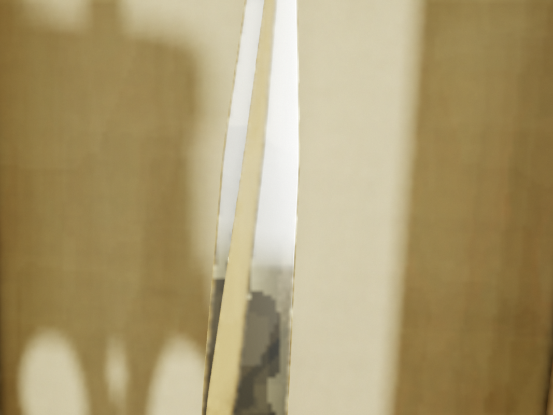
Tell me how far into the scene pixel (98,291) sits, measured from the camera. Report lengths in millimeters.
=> 188 mm
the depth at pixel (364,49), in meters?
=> 0.17 m
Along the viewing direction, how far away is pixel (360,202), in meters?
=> 0.18 m
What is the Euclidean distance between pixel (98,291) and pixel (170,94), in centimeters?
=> 5 cm
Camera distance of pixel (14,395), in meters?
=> 0.19 m
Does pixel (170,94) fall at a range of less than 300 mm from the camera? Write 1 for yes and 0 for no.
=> 1
